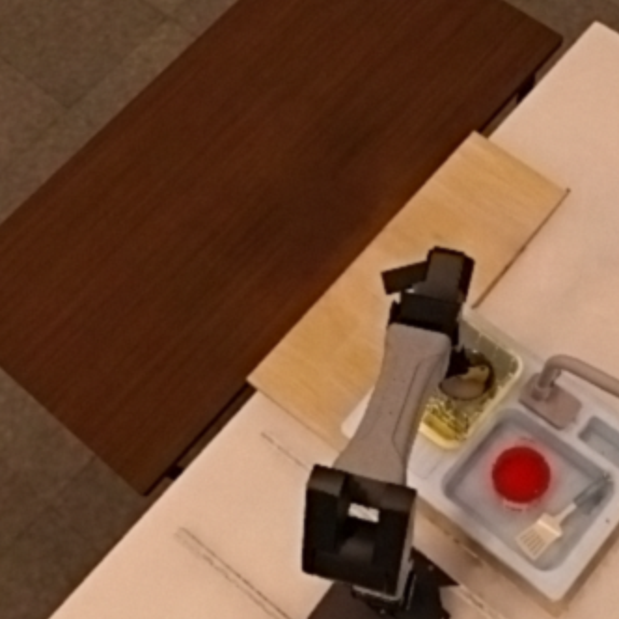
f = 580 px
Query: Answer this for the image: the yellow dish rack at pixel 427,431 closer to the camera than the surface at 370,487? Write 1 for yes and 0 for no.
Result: 0
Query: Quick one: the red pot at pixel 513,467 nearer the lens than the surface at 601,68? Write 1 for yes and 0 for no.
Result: 1
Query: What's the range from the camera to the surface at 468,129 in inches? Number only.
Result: 47.8
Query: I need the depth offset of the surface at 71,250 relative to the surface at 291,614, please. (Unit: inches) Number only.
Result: 16.6
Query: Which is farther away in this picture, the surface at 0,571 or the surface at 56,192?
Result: surface at 0,571
